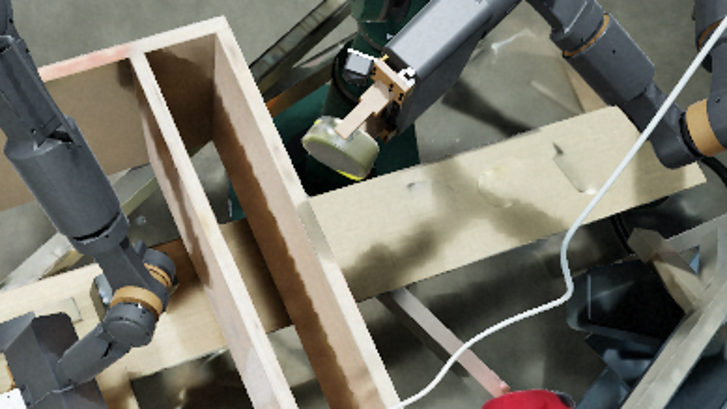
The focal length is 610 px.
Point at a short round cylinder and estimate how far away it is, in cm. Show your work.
Position in the image: (320, 142)
Edge pixels: (309, 130), (373, 162)
Size in pixels = √((373 − 309)² + (162 − 130)²) = 72 px
Actual size ≈ 6.5 cm
Depth = focal length × actual size / size in pixels = 610 × 6.5 / 72 = 55.1 cm
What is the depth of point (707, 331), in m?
1.068
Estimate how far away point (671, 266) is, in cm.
121.4
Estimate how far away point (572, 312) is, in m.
1.351
